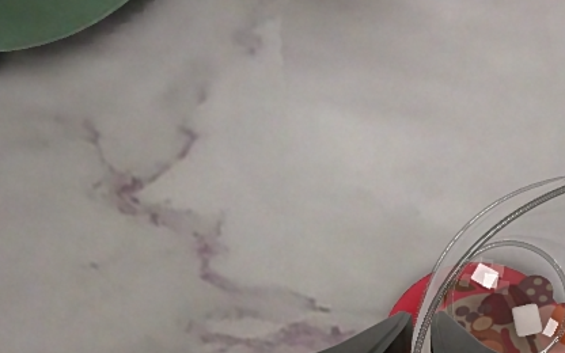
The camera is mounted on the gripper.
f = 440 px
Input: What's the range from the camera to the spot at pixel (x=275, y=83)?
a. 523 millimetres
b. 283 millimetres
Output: b
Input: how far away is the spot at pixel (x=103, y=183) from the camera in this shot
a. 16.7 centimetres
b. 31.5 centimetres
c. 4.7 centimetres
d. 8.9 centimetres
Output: b
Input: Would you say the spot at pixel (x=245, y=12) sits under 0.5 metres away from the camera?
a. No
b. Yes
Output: b
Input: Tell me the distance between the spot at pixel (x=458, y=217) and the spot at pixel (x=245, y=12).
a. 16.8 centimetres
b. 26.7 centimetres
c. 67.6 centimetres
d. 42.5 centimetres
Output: a
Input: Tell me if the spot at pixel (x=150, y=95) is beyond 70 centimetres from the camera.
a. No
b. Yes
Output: a
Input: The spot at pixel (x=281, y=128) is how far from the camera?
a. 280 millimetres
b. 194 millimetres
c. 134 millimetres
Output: a
